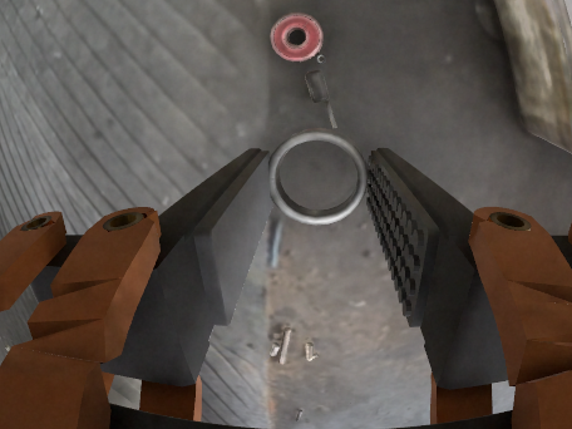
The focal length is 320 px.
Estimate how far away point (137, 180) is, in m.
0.132
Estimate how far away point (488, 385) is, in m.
0.044
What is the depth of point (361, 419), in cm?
20.7
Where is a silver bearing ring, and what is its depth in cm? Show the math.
Location: (301, 216)
Endpoints: (268, 176), (367, 176)
Size in pixels = 367 − 268 = 99 px
Physical size ≈ 3.2 cm
Depth = focal length × physical size / size in pixels = 320 × 3.2 / 99 = 10.3 cm
